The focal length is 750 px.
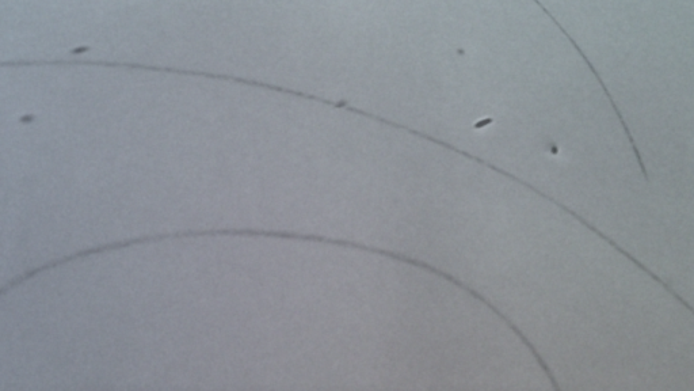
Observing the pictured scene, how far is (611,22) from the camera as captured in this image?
0.259 metres

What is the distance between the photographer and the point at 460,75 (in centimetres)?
24.1

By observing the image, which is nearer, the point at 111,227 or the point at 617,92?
the point at 111,227

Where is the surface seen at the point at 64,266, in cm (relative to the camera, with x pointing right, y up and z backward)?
(-7.4, -1.9, -19.6)

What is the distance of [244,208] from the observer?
8.26 inches

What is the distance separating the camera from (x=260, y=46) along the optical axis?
239 millimetres

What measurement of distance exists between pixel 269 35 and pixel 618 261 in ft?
0.419

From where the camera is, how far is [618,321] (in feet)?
0.669

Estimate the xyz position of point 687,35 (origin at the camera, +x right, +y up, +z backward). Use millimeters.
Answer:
(118, 55, -259)

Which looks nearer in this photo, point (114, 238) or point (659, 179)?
point (114, 238)

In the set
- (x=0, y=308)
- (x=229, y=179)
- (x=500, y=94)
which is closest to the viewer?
(x=0, y=308)

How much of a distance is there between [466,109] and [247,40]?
0.074 metres

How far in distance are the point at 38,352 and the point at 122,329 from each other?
0.021 m

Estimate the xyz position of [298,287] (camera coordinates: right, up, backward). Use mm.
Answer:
(-13, -24, -200)

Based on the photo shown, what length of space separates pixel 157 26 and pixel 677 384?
185 mm

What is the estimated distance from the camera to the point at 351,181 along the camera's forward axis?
218 millimetres

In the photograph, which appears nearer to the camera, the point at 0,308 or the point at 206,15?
the point at 0,308

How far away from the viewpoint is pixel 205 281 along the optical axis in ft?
0.650

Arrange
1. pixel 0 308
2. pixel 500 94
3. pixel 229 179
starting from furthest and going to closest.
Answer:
1. pixel 500 94
2. pixel 229 179
3. pixel 0 308

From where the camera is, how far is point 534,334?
200 millimetres

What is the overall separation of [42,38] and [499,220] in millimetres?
151

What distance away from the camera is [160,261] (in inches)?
7.86

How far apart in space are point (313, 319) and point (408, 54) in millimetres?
96
